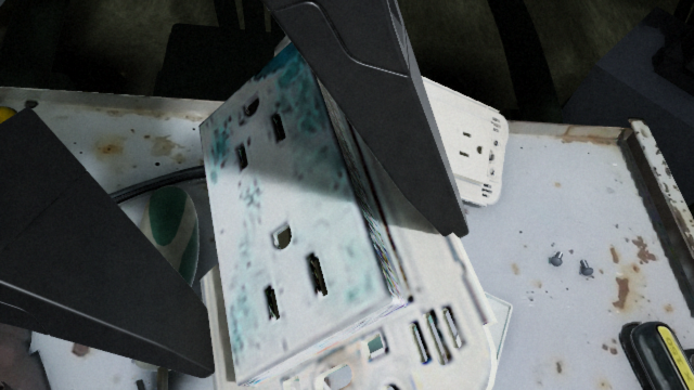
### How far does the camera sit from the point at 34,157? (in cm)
11.2 cm.

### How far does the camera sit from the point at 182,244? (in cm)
25.6 cm.

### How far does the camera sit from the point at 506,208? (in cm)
33.5 cm.

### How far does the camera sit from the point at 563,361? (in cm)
28.2 cm.

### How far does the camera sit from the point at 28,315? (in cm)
9.7 cm.

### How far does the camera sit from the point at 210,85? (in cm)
68.1 cm.

